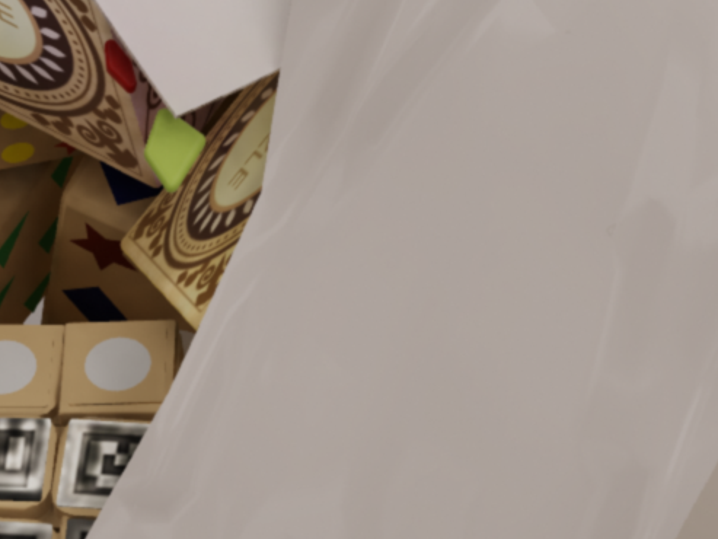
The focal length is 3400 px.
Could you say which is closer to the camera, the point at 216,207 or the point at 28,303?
the point at 216,207

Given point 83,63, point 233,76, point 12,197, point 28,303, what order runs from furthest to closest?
1. point 28,303
2. point 12,197
3. point 83,63
4. point 233,76

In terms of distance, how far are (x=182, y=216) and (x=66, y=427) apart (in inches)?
1.40

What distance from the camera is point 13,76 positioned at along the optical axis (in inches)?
19.97

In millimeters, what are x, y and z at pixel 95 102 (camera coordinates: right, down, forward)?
(-39, -25, 501)

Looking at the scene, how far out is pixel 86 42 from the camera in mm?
487

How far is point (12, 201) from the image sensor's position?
55.8 cm

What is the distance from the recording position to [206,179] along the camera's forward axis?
19.81 inches

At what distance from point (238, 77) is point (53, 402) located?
6.6cm

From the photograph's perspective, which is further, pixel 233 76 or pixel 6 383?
pixel 6 383

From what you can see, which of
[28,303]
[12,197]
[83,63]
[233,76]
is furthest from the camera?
[28,303]

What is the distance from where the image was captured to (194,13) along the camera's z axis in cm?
46.4

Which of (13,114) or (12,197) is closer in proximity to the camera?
(13,114)

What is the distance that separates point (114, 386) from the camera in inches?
19.69

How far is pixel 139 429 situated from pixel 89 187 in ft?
0.21

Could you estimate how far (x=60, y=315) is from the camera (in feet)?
1.89

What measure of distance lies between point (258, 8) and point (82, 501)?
77 mm

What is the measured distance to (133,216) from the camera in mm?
546

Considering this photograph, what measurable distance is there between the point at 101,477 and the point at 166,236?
37 mm

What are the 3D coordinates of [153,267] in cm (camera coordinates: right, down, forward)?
(-3.0, 0.0, 49.6)

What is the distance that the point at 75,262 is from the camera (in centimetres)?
56.0

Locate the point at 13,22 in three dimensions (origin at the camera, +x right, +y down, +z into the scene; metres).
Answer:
(-0.050, -0.036, 0.494)
